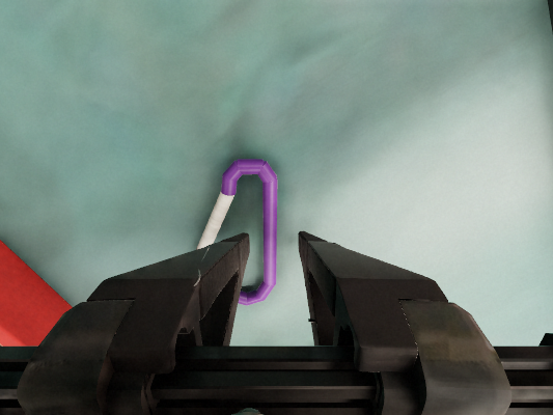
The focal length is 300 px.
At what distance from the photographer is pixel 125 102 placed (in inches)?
4.97

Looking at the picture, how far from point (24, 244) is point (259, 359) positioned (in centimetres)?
15.4

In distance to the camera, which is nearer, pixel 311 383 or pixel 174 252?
pixel 311 383

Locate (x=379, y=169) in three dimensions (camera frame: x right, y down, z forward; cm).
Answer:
(4.9, -1.8, 14.3)

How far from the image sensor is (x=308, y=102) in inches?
5.08

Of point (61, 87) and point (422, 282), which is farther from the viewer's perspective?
point (61, 87)

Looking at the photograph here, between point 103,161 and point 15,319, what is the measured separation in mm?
86

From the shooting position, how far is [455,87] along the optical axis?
129mm

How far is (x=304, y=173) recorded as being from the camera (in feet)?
0.468

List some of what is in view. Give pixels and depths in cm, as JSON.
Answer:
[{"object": "carabiner", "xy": [246, 298], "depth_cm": 16.5}]

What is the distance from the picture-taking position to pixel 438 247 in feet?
0.535

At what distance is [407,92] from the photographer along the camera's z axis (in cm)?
12.9

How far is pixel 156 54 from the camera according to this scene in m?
0.119

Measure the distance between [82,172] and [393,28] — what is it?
14.8cm

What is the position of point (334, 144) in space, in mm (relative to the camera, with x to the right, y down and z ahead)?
(27, -29, 137)

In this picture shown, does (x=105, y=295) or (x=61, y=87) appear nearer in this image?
(x=105, y=295)

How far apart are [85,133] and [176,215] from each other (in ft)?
0.175

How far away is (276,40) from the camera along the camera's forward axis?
0.119 meters
